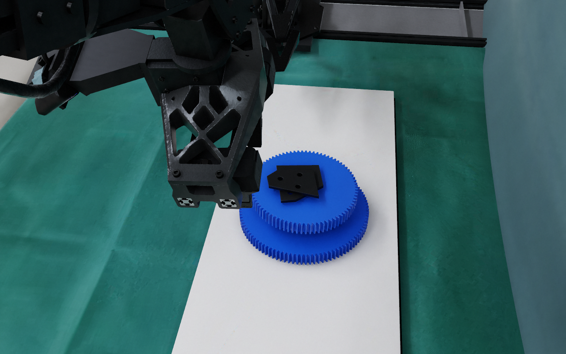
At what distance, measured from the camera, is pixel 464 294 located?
24.21 inches

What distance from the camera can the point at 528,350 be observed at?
55.9cm

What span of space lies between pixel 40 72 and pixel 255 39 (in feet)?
0.493

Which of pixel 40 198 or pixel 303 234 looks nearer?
pixel 303 234

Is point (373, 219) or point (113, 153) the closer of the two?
point (373, 219)

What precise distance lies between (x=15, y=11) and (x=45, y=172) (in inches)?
24.24

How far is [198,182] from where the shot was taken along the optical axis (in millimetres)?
376

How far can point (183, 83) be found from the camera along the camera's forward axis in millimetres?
389

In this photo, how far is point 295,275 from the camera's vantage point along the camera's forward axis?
61.7 cm

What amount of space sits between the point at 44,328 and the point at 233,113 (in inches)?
13.85

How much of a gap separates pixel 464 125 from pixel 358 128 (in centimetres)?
15.8

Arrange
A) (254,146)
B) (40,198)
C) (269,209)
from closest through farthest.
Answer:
(254,146) < (269,209) < (40,198)

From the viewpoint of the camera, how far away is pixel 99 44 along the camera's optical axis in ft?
1.289

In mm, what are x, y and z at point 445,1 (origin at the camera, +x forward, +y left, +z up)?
(1111, -311, 336)

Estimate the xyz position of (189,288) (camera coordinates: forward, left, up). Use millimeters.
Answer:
(626, 101, -120)

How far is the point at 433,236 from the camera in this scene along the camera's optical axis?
0.677 meters

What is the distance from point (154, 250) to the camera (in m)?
0.666
